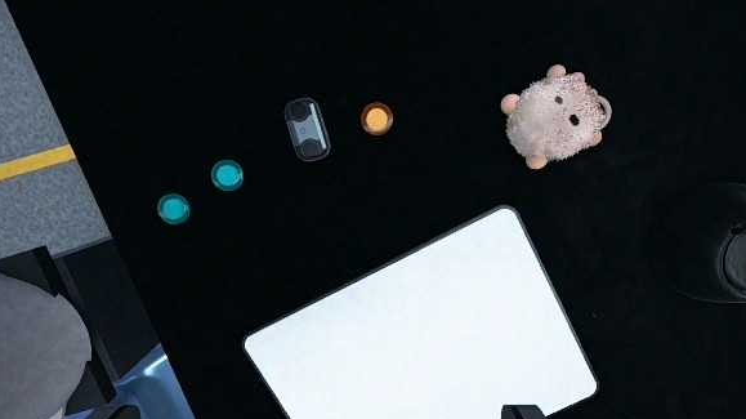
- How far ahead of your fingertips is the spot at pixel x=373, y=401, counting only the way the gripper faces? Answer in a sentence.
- The axial distance from the jaws to the spot at pixel x=373, y=401 is 233 mm.
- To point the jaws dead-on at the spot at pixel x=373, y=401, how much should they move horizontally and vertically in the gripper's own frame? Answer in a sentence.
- In gripper coordinates, pointing the fingers straight at the spot at pixel x=373, y=401 calls for a shift of 17 mm right and 190 mm down.
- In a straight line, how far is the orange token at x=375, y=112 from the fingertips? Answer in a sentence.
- Distance from the claw tips to the orange token at x=375, y=112 is estimated at 254 mm.
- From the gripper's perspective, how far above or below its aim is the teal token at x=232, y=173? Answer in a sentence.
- To bring the jaws onto the teal token at x=232, y=173 vertically in the wrist view, the gripper should travel 45 mm up.
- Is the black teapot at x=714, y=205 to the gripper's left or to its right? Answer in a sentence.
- Measured against the claw, the black teapot at x=714, y=205 lies right.
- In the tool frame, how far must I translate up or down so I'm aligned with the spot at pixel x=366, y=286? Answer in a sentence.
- The TCP, moving up or down in the tool frame to center on the spot at pixel x=366, y=286, needs to go 65 mm down.
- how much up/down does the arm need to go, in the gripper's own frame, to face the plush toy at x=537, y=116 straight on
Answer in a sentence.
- For the arm to point straight at the plush toy at x=537, y=116, its up/down shift in the gripper's own frame is 93 mm up.
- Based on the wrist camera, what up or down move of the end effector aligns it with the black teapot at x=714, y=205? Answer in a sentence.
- To bring the jaws onto the black teapot at x=714, y=205 vertically in the wrist view, the gripper should travel 20 mm up.
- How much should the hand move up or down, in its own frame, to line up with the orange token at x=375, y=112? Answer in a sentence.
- The up/down move of the end effector in its own frame that lines it up with the orange token at x=375, y=112 is 99 mm up.
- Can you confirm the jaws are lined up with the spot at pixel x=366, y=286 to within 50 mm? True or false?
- False
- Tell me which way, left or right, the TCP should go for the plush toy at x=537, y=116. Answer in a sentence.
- To reach the plush toy at x=537, y=116, the hand has to go right.
